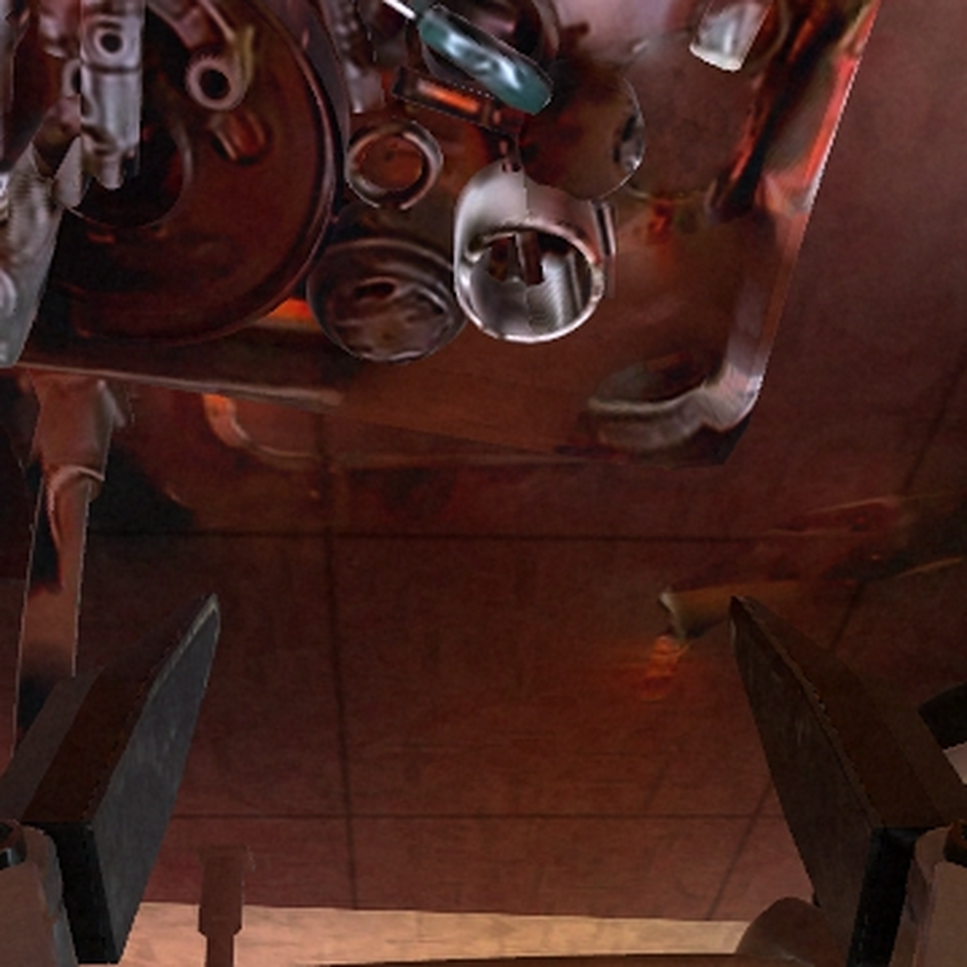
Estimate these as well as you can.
Operator: Give the depth of the small teal screwdriver at x=514, y=81 relative to the camera.
A: 329 mm B: 670 mm C: 2771 mm D: 1362 mm
Robot: A: 329 mm
Operator: Moving forward 100 mm along where it's aimed, does the hand stay short of the spot at x=98, y=288?
A: No B: Yes
Robot: B: Yes
Operator: Give me the in-plane correction for aiming the gripper at the small teal screwdriver at x=514, y=81.
A: 15 mm right, 65 mm down B: 15 mm right, 65 mm up
Robot: B: 15 mm right, 65 mm up
Operator: For alignment with the spot at x=98, y=288, what lateral step should the arm take?
A: 141 mm left B: 141 mm right
Robot: A: 141 mm left
